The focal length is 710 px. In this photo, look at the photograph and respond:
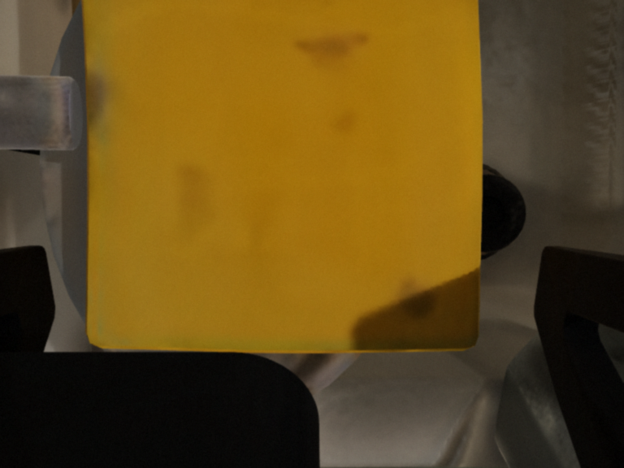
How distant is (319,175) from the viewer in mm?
125

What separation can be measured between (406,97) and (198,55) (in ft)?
0.123

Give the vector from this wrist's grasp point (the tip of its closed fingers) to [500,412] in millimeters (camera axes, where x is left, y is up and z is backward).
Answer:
(-78, -63, -152)

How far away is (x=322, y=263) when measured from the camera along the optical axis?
0.125 metres

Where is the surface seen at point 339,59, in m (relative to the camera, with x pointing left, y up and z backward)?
(-0.005, 0.031, -0.125)

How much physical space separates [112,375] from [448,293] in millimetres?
88

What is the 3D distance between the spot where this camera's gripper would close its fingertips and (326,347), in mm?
14

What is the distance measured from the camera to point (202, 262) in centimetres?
12.4

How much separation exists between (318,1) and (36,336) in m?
0.077

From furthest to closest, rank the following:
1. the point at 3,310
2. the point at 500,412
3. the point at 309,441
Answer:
the point at 500,412
the point at 3,310
the point at 309,441

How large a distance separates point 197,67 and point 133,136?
0.054 feet

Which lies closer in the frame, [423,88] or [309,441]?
[309,441]

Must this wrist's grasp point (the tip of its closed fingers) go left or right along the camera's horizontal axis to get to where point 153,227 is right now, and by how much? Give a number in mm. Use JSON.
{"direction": "left", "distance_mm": 25}

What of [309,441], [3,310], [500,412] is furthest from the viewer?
[500,412]

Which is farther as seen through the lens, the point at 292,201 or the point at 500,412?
the point at 500,412

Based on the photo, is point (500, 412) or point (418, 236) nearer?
point (418, 236)

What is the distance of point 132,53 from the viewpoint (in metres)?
0.123

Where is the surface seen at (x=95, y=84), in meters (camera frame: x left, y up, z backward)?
(0.038, 0.026, -0.123)

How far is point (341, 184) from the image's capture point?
0.411 feet

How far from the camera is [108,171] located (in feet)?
0.405

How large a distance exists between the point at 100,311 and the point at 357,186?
5.0 centimetres

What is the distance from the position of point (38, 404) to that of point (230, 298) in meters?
0.080

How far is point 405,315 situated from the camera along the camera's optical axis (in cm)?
12.6

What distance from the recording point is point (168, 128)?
124mm

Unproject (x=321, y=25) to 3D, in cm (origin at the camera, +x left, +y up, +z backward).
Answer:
(-0.2, 3.7, -12.4)

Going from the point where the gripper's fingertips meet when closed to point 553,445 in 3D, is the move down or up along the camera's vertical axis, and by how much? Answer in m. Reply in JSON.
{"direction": "down", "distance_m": 0.063}

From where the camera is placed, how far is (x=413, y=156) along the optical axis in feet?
0.412
